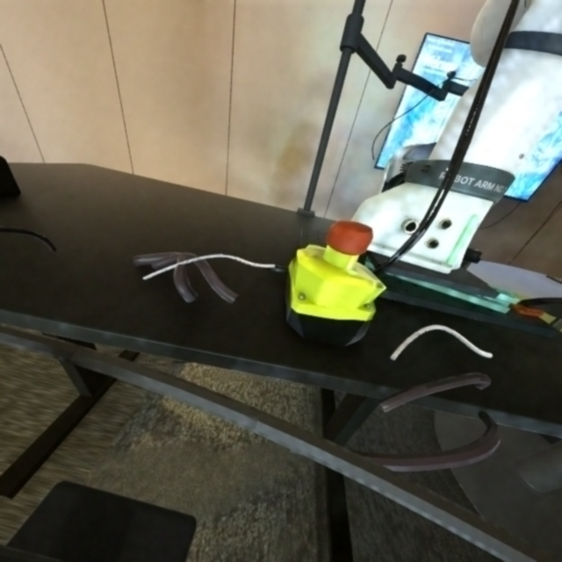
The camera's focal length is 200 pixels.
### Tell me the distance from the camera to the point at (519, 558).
2.9 cm

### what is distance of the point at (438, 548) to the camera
64.3 cm

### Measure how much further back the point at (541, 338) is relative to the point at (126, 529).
20.1 cm

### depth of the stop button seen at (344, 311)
16.1 cm

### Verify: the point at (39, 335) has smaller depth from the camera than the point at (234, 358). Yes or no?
Yes

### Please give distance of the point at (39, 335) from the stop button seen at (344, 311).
15.9 cm

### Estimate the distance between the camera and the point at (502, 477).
83.5 cm

